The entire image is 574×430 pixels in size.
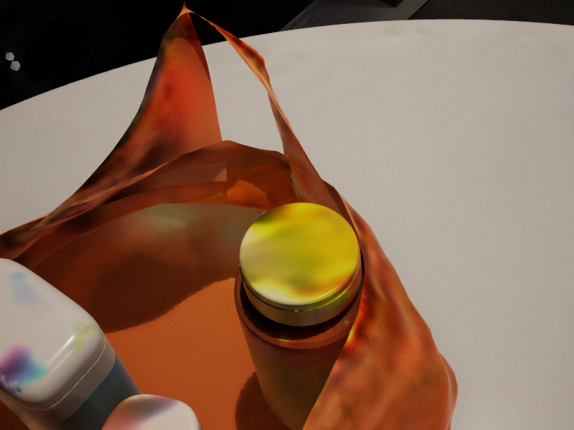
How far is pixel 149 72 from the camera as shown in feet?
1.555

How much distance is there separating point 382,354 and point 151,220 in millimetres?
156

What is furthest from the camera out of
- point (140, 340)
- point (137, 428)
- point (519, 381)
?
point (140, 340)

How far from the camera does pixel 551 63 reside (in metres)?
0.447

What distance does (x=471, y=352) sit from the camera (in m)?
0.358

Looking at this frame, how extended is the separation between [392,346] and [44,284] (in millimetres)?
121

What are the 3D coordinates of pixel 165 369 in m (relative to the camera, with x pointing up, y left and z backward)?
(-0.068, 0.053, -0.368)

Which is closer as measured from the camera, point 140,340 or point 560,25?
point 140,340

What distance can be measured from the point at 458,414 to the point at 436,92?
178 millimetres

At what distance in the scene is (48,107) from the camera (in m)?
0.467

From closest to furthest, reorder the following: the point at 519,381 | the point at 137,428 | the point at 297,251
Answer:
1. the point at 137,428
2. the point at 297,251
3. the point at 519,381

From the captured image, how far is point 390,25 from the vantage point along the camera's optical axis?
475 mm

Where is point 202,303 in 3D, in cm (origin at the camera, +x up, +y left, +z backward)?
(-4.1, 3.9, -38.5)

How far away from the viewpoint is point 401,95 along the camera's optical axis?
1.459 ft

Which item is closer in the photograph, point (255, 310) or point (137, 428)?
point (137, 428)

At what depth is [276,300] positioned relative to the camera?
259 millimetres

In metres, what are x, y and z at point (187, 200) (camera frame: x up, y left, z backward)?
(0.006, 0.042, -0.353)

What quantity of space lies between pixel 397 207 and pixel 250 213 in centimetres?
7.1

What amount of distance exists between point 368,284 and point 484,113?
0.621 ft

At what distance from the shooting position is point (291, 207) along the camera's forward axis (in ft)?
0.911

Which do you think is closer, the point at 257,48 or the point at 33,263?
the point at 33,263

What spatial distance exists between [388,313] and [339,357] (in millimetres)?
27

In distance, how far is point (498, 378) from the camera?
1.150ft
